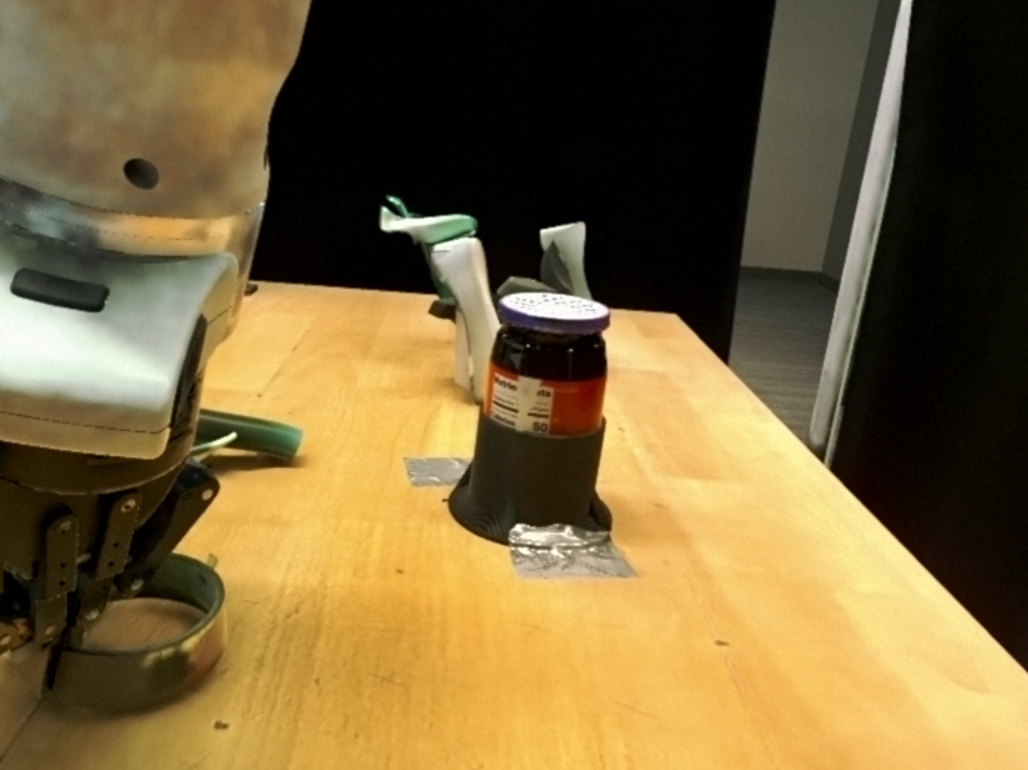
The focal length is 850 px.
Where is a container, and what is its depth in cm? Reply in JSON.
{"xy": [557, 388], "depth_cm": 48.7}
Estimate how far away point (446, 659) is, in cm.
39.8
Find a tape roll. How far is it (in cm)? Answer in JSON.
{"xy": [159, 670], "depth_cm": 34.8}
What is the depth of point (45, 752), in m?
0.326
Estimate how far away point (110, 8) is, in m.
0.191
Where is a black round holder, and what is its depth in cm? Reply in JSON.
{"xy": [495, 489], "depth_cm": 51.4}
